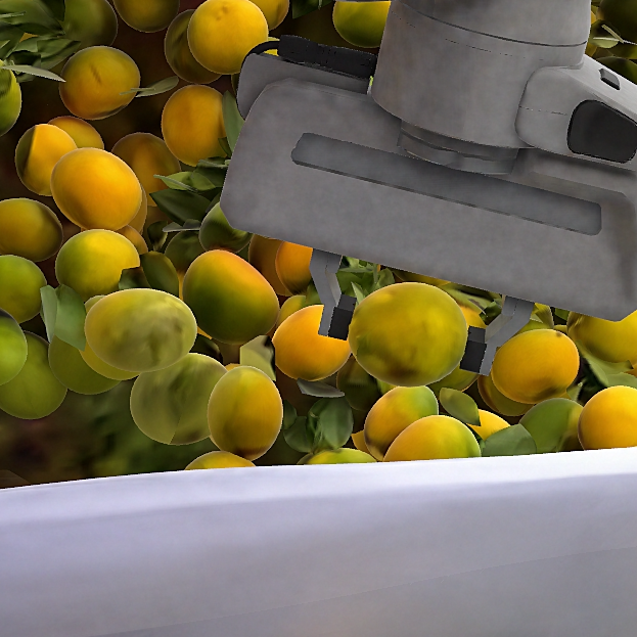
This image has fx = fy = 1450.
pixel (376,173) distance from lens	0.656 metres
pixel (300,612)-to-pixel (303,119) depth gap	0.162 metres
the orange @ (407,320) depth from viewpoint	0.676 metres
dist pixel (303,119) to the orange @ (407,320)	0.106 metres
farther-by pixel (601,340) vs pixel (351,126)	0.313 metres
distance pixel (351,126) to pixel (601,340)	0.372 metres
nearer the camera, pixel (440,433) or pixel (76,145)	pixel (440,433)
